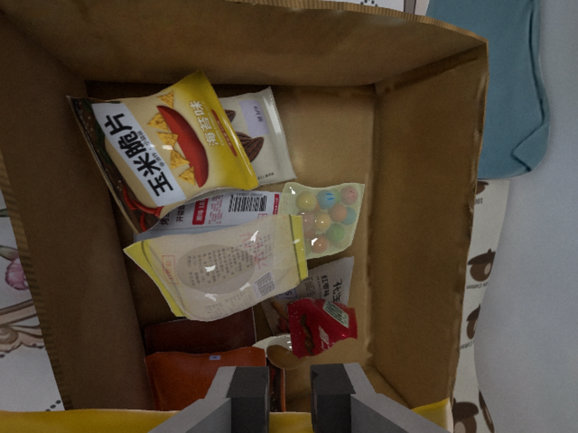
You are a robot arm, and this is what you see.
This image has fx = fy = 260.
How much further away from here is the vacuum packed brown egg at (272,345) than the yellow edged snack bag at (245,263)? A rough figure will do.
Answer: 2 inches
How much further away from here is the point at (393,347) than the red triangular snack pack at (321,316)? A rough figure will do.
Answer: 3 inches
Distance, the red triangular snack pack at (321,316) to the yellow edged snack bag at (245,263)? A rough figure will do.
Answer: 3 inches
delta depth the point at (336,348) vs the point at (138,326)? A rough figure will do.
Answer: 3 inches
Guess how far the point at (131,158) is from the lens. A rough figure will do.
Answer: 6 inches
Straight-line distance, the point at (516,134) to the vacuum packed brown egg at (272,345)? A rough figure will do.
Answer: 35 inches
